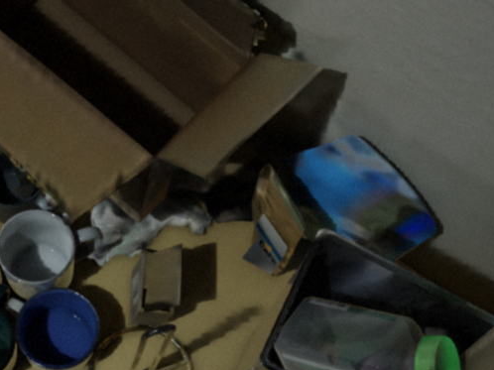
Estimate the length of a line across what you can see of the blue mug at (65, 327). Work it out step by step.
Actual span ≈ 9.9 cm
Edges: (17, 343), (99, 317)
Span in pixels = √((99 − 17)² + (343 − 317)²) = 86 px
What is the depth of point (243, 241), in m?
1.172
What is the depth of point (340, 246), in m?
0.820
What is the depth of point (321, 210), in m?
1.075
